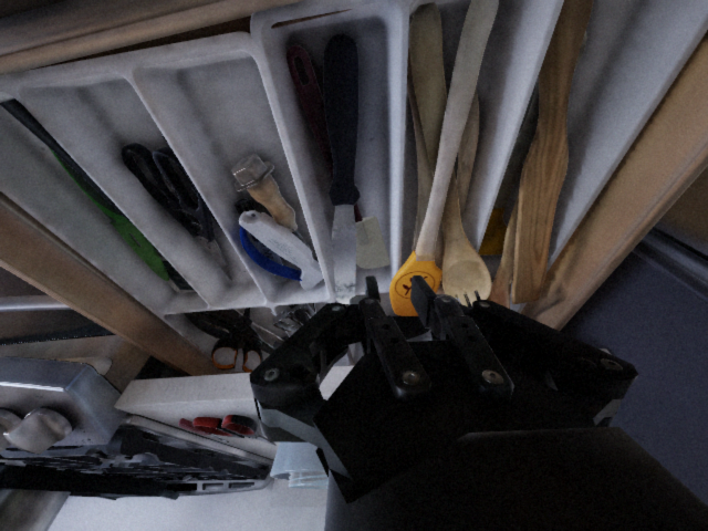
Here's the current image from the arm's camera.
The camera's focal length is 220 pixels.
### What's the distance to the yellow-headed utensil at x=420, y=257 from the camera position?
25.6 cm

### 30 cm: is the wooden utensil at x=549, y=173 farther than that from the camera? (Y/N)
N

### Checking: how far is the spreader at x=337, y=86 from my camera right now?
17.8 cm

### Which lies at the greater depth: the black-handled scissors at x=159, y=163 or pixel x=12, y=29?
The black-handled scissors at x=159, y=163

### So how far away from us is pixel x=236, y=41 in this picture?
14.4 cm

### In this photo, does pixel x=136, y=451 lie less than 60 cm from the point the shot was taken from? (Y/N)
Y

